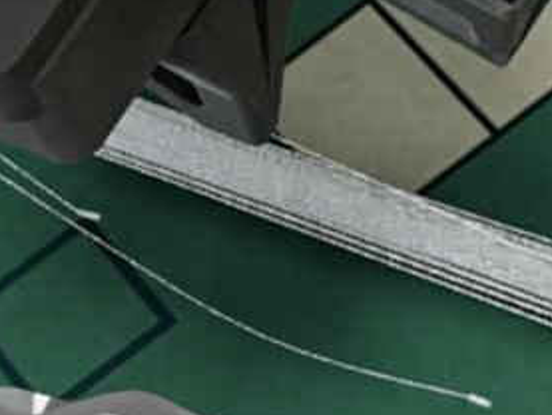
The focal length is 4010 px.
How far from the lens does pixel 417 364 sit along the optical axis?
0.72m

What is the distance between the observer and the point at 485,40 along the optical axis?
59.3 centimetres

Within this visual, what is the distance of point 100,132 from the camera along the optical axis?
0.63 meters

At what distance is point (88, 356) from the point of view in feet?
2.44

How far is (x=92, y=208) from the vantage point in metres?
0.76

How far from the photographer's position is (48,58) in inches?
24.25

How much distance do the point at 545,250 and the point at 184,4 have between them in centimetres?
11.1

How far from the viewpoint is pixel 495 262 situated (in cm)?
71.9

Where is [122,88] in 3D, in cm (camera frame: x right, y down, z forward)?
(-2.4, -1.9, 63.3)

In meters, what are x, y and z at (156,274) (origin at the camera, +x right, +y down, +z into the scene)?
(-0.022, 0.012, 0.747)

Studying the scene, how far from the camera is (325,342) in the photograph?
73.2 cm

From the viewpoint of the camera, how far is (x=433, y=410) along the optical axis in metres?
0.72

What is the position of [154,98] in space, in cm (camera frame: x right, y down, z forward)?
(-2.3, -2.1, 76.7)

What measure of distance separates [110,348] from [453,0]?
175 mm
